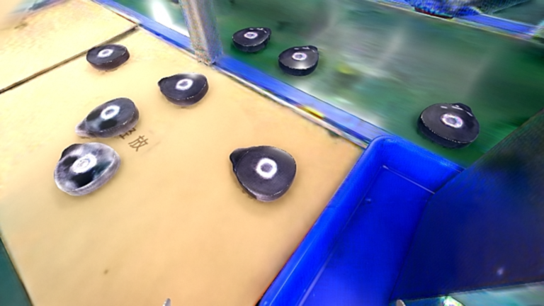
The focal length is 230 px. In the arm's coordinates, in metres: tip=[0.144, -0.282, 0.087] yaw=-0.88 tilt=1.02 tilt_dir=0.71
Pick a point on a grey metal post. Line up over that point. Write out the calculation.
Grey metal post: at (195, 16)
Spot straight below the gripper: (283, 303)
Error right in the picture: about -0.123 m
Error up in the picture: about 0.365 m
Picture right, in the arm's axes = (cos(yaw), sin(yaw)) = (cos(-0.88), sin(-0.88)) = (0.637, -0.771)
Picture up, in the arm's axes = (-sin(yaw), cos(yaw)) = (0.771, 0.637)
Move = error right * picture right + error up * picture up = -0.123 * (0.637, -0.771) + 0.365 * (0.771, 0.637) = (0.203, 0.327) m
New position = tip + move = (0.144, -0.282) + (0.203, 0.327) = (0.347, 0.045) m
Length of the move = sqrt(0.203^2 + 0.327^2) = 0.385 m
Already lined up (within 0.02 m)? 0.385 >= 0.02, so no
